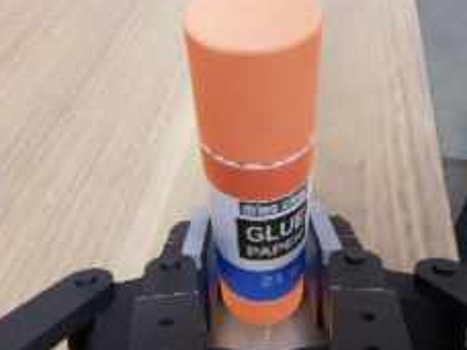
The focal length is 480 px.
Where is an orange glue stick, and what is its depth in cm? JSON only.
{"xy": [277, 209], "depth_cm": 11.2}
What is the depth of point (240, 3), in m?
0.09
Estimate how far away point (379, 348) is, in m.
0.07
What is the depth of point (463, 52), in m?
1.15
